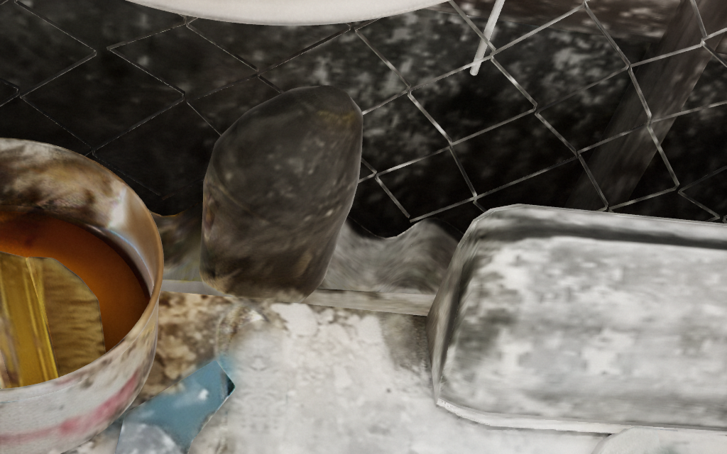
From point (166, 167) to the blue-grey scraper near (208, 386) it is 415 millimetres.
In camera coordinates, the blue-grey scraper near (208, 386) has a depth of 724 millimetres.
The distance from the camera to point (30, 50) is 992 millimetres.
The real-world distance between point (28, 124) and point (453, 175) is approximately 383 millimetres.
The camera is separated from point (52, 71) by 1009 millimetres.
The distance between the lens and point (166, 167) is 1101 millimetres.
